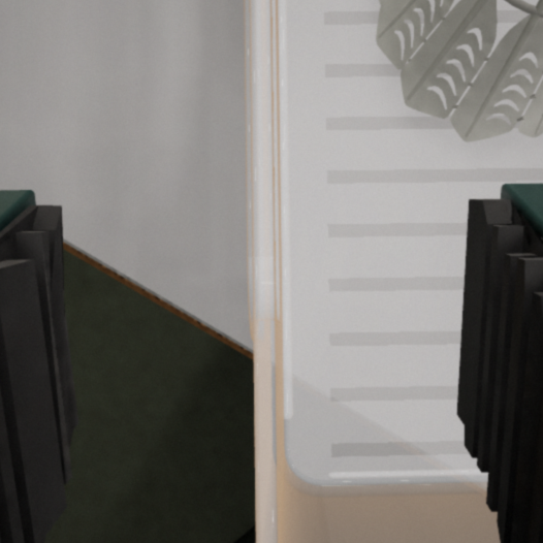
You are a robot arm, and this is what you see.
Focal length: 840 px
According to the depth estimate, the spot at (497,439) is 6.7 cm from the camera.
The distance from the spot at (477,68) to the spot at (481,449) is 8.7 cm.
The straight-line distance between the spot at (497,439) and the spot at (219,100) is 11.4 cm.
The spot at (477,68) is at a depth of 14.3 cm.
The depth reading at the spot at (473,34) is 13.7 cm.
